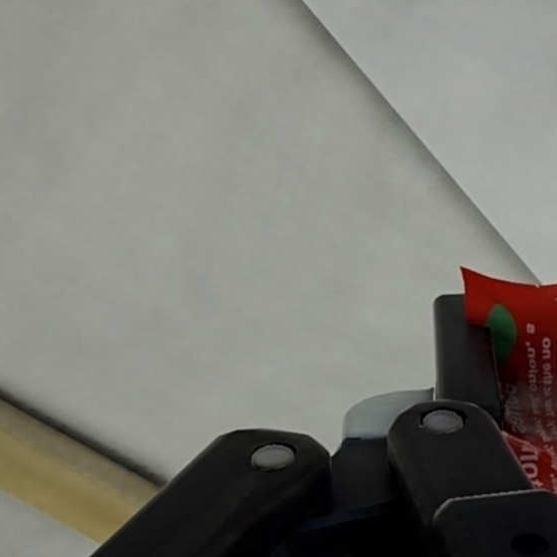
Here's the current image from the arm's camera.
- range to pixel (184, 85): 24.0 centimetres
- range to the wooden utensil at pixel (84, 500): 32.5 centimetres
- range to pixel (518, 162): 24.0 centimetres
